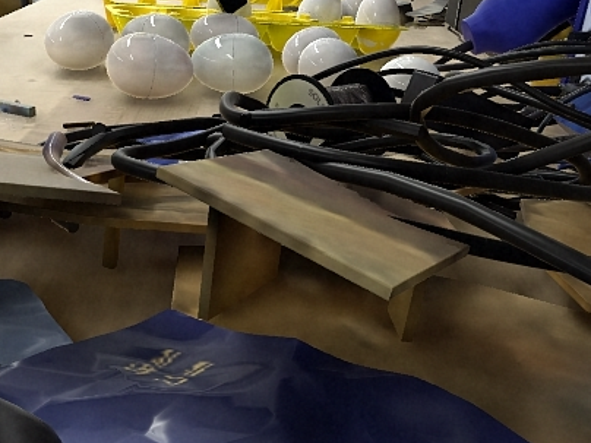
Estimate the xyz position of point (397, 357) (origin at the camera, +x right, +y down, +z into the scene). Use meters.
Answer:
(0.029, 0.039, 0.224)

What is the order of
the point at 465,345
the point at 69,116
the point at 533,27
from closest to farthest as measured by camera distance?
the point at 465,345 < the point at 69,116 < the point at 533,27

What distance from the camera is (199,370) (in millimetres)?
196

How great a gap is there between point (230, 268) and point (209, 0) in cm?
59.2

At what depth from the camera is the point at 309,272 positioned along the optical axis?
0.279m

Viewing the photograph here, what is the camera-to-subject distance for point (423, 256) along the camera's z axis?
195 mm

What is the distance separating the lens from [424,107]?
27.2 cm

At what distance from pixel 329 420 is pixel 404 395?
21 millimetres

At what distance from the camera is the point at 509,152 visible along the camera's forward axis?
1.584ft

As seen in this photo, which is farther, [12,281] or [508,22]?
[508,22]

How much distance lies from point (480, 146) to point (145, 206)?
0.167 m

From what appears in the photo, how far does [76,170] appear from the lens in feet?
0.809

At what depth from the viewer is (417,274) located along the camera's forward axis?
0.180 m

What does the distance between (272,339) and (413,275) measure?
0.048 metres

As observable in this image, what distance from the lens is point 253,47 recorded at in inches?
22.70

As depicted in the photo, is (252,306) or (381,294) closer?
(381,294)

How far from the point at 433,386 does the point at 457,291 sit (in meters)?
0.095

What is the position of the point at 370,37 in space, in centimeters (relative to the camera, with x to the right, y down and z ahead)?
(7.5, -18.3, 77.8)

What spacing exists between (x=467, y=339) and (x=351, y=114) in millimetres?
90

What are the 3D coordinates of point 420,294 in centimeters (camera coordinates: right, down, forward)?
(3.7, 2.1, 22.8)

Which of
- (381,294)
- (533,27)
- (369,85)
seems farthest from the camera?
(533,27)

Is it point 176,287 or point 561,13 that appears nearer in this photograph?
point 176,287

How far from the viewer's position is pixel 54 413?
6.83 inches
